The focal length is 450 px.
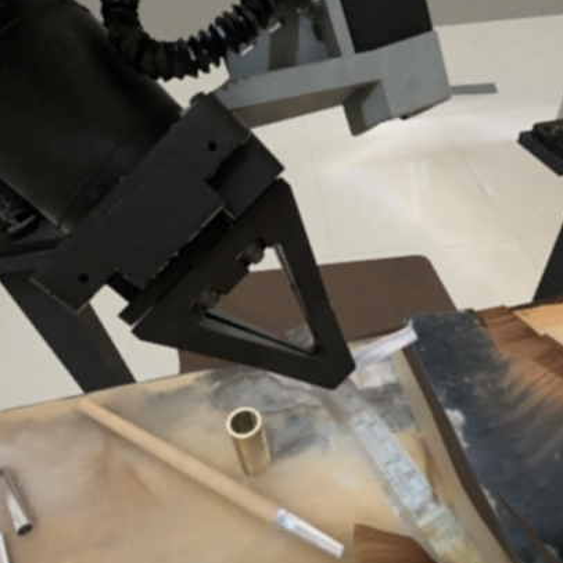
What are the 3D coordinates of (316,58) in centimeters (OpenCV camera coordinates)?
(1.3, -7.4, 15.8)

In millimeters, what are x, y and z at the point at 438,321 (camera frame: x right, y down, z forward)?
(99, 26, 268)

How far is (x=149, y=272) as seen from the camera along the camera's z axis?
0.116m

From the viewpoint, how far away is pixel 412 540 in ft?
0.629

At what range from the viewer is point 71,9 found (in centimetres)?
13.8

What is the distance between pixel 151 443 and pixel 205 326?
0.407ft

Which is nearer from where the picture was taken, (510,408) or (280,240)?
(280,240)

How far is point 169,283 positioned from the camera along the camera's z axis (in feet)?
0.466

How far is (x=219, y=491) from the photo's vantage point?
0.219m

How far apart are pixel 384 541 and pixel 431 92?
18.7 centimetres

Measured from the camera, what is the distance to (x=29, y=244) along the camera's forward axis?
1.306ft

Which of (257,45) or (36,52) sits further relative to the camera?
(257,45)

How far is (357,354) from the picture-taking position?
0.179m

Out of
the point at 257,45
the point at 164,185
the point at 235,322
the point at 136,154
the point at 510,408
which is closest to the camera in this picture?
the point at 164,185

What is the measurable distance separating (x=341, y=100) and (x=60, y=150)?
3.81 inches

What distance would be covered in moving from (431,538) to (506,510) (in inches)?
1.46

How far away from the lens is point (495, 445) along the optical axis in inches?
7.97
